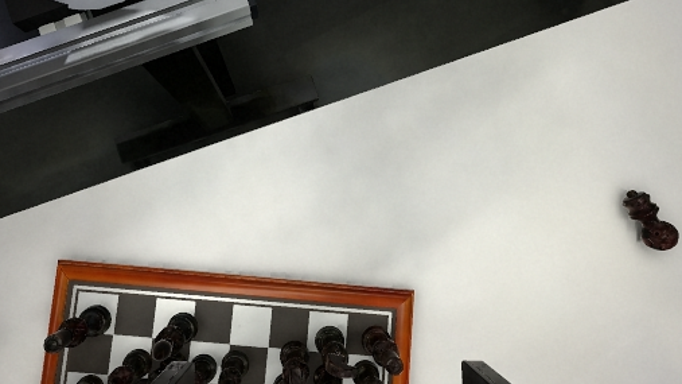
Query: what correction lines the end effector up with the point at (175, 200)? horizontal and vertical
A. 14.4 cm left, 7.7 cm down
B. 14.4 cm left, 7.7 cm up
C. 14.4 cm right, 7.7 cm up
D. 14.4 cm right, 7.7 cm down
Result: B. 14.4 cm left, 7.7 cm up
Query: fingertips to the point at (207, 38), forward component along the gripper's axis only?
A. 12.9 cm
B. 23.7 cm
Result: B. 23.7 cm
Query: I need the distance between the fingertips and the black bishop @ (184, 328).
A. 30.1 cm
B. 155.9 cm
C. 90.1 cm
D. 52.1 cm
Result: A. 30.1 cm
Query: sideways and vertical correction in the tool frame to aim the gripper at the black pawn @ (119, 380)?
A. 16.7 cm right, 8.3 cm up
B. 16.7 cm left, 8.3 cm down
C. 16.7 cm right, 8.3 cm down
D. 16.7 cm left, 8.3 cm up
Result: B. 16.7 cm left, 8.3 cm down
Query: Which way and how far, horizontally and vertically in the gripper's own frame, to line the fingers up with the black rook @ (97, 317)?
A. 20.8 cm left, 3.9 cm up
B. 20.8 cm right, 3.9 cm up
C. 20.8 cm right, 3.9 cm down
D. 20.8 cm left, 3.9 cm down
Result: D. 20.8 cm left, 3.9 cm down
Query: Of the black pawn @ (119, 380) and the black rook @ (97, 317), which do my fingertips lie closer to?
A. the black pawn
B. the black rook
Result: A. the black pawn
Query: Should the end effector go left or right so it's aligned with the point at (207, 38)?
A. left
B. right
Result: A. left
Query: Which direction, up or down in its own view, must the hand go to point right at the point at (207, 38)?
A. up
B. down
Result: A. up
